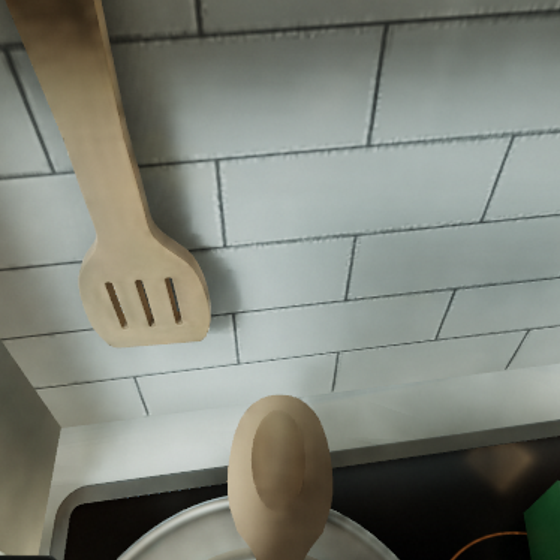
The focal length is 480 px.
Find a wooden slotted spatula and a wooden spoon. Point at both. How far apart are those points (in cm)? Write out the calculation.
Wooden slotted spatula: pixel (72, 26), depth: about 10.1 cm
Wooden spoon: pixel (297, 478), depth: about 16.6 cm
Gap across the image: about 13.0 cm
Depth gap = 16.6 - 10.1 = 6.5 cm
Total distance = sqrt(gap across the image^2 + depth gap^2) = sqrt(13.0^2 + 6.5^2) = 14.5 cm
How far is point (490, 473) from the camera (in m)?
0.23
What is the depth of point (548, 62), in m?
0.14
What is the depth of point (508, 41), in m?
0.14
